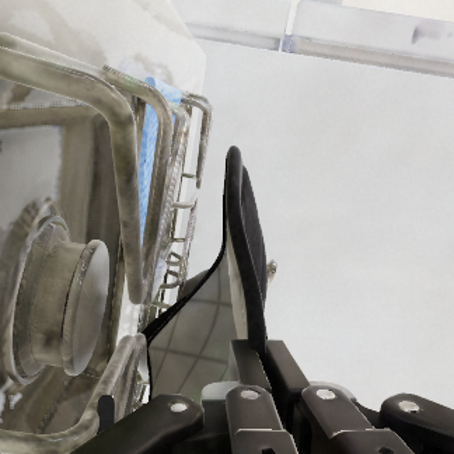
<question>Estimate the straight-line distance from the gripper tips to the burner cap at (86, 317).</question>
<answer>85 mm.</answer>
